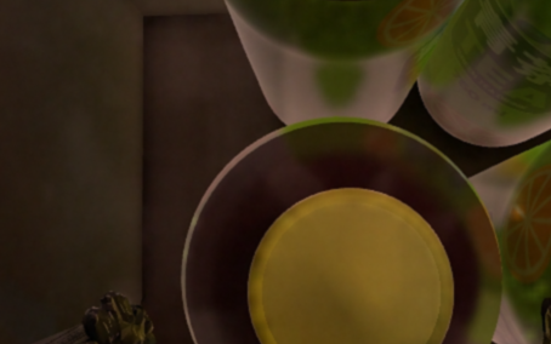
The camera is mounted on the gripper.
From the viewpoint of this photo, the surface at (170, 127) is 36.3 cm away.
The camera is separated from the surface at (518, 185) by 17.3 cm.
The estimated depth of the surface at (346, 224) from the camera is 10.6 cm.
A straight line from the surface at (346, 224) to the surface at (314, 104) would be 14.7 cm long.
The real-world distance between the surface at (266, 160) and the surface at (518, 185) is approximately 6.9 cm.
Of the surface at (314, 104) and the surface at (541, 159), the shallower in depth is the surface at (541, 159).
